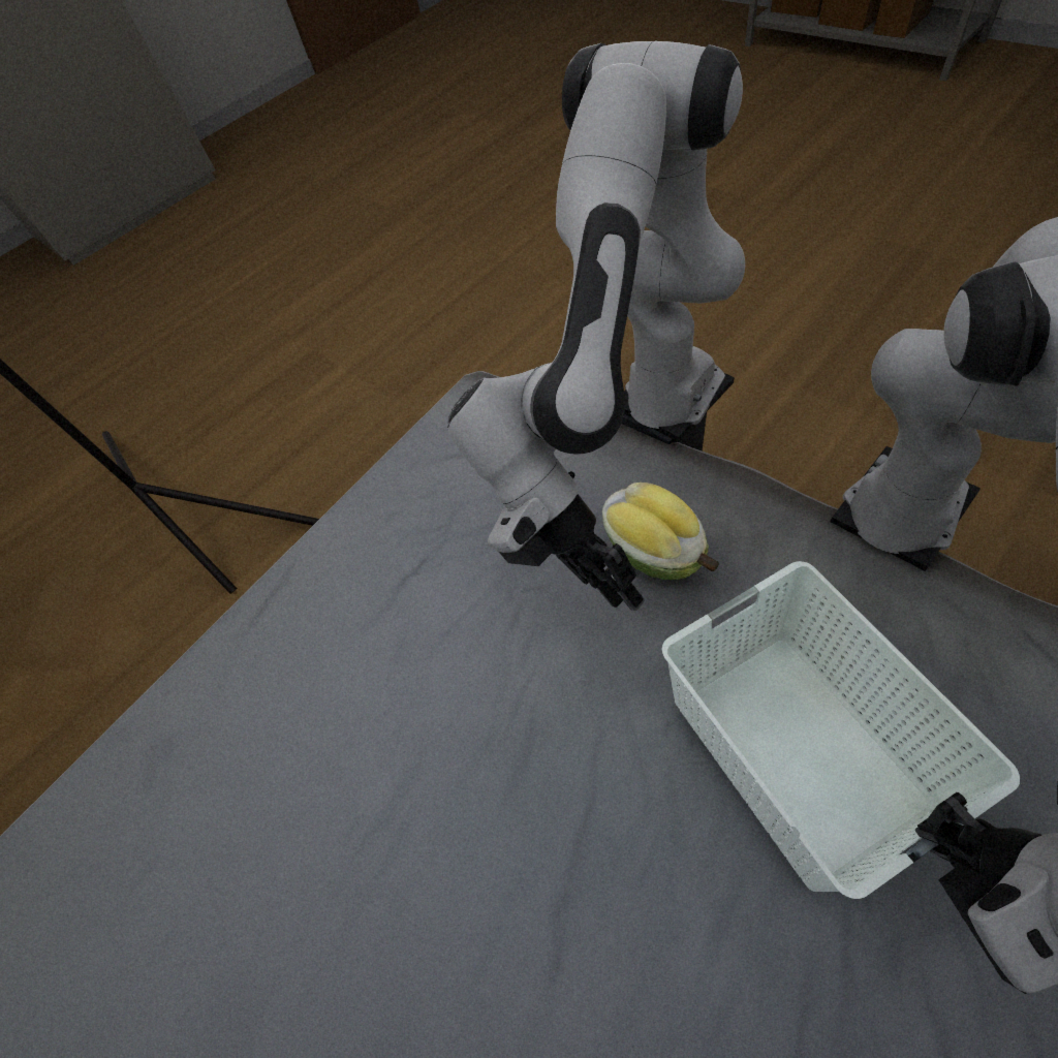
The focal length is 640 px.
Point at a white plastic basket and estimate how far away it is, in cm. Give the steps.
Position in the image: (861, 796)
Endpoints: (736, 789), (912, 663)
Size in the image = √((912 − 736)² + (789 − 663)²) = 216 px
Real size ≈ 28.0 cm
Distance from the camera = focal length × real size / size in the image = 640 × 28.0 / 216 = 83.0 cm
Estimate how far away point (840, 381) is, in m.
2.042
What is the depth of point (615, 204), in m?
0.669
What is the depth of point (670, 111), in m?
0.739
